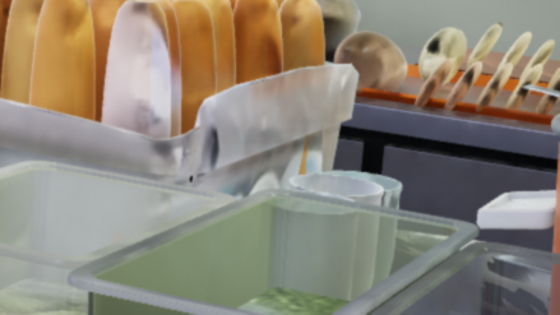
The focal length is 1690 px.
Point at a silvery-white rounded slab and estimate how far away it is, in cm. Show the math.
Position in the image: (146, 47)
Opposite edges: (105, 70), (170, 70)
Apparent size = 170 − 105 = 65 px
Actual size ≈ 5.2 cm
Depth = focal length × actual size / apparent size = 1690 × 5.2 / 65 = 135.2 cm
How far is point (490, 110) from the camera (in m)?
2.669
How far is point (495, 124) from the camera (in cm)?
261.5
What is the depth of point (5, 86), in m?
1.451
